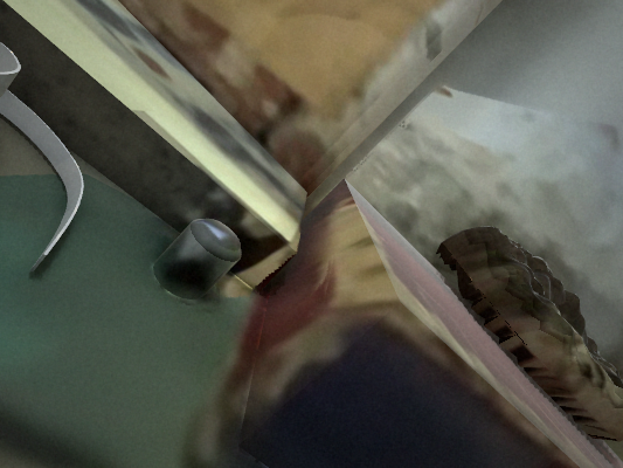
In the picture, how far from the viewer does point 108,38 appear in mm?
200

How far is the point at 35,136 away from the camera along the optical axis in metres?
0.146

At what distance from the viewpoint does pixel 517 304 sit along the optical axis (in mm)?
192

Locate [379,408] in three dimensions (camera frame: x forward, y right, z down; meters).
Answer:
(0.098, 0.025, 0.062)

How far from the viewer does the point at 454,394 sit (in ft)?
0.312

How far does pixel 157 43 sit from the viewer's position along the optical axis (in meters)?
0.270

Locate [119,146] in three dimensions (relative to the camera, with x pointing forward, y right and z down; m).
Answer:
(0.164, -0.104, -0.048)

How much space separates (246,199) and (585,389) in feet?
0.863

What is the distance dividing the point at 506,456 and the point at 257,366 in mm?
108

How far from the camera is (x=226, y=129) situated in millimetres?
252

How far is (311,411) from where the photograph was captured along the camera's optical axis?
99mm

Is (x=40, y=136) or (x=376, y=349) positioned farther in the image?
(x=40, y=136)

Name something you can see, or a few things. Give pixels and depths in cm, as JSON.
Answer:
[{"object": "dark crumpled rag", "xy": [526, 307], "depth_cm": 18.6}, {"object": "thin grey strap coil", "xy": [12, 107], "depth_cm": 14.5}]

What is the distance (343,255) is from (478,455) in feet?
0.325

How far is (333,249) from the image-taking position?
16.8 cm

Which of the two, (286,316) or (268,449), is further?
(286,316)

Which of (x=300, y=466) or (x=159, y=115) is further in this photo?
(x=159, y=115)

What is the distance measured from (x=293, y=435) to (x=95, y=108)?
0.184 m
